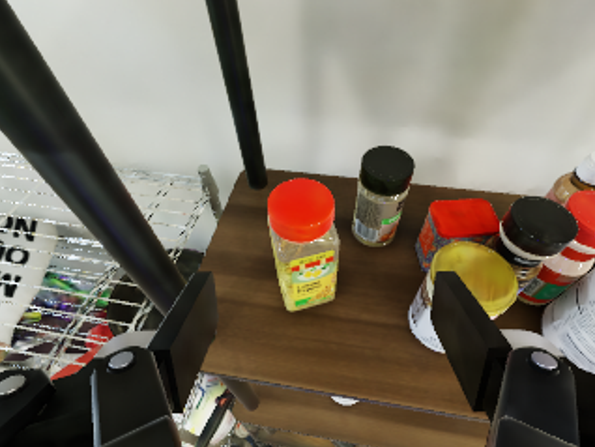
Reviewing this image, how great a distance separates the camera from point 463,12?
0.40 meters

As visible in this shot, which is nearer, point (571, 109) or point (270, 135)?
point (571, 109)

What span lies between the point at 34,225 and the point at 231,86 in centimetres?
90.0

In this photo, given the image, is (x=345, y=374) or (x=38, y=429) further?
(x=345, y=374)

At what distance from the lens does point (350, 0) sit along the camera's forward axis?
415mm

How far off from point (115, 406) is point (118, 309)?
84.6 centimetres

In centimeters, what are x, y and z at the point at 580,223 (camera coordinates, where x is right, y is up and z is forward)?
(23.7, 0.0, 26.5)

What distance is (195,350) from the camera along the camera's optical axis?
0.10 meters

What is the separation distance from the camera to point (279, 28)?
1.508 ft

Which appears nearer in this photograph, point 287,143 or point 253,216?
point 253,216

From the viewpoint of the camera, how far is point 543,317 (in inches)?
13.54

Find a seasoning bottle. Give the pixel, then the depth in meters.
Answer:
[305,275], 0.312 meters

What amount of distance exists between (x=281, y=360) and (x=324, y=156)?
380mm

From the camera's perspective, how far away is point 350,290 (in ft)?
1.25

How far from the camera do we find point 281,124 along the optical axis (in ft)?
1.89

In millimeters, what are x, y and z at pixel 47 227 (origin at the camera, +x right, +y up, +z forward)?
(-681, -10, 965)

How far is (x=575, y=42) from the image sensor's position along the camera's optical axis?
0.39 metres

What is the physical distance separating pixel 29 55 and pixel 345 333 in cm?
32.3
